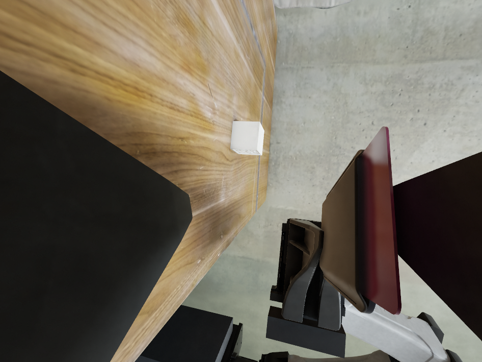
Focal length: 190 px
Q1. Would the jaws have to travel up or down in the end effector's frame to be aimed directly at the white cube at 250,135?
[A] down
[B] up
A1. [A]

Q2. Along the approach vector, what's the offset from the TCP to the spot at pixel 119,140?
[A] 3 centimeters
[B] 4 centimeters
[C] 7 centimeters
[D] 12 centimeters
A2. [C]

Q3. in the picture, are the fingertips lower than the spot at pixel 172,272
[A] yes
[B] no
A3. [B]

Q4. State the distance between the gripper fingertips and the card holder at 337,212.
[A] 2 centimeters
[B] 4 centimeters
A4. [B]

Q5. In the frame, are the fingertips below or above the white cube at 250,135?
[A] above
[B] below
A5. [B]

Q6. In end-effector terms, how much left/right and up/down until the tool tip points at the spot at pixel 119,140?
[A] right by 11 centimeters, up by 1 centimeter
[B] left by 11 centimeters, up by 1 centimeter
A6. [B]

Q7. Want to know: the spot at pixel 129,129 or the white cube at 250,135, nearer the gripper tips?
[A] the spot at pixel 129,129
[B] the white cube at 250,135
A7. [A]

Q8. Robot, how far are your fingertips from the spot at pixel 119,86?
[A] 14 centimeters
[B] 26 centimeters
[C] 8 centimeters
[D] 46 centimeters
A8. [A]

